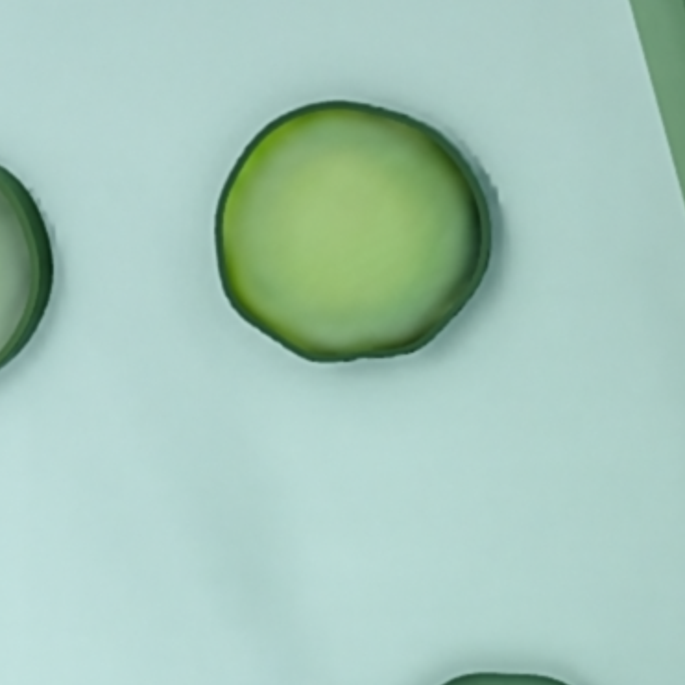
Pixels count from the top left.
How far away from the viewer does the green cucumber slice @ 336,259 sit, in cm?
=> 19.8
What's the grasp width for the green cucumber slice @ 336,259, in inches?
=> 1.2
